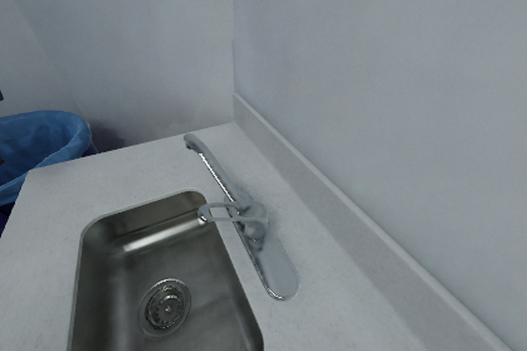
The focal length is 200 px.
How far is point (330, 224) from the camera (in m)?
0.407
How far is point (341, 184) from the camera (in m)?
0.363
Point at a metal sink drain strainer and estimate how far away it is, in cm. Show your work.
Pixel: (164, 301)
Endpoints: (154, 296), (177, 318)
Apparent size = sqrt((177 - 154)**2 + (318 - 296)**2) = 32 px
True size ~ 7.3 cm
Distance from the camera = focal length * true size / apparent size = 200 * 7.3 / 32 = 45.6 cm
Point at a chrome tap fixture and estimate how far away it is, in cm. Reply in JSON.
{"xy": [254, 215], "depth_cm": 32.8}
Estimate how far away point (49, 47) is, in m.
0.826
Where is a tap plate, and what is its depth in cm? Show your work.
Pixel: (274, 279)
Endpoints: (254, 264), (282, 250)
Apparent size = sqrt((282 - 254)**2 + (264 - 250)**2) = 31 px
True size ~ 5.8 cm
Distance from the camera = focal length * true size / apparent size = 200 * 5.8 / 31 = 37.4 cm
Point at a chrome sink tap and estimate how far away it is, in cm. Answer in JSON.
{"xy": [213, 166], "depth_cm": 39.2}
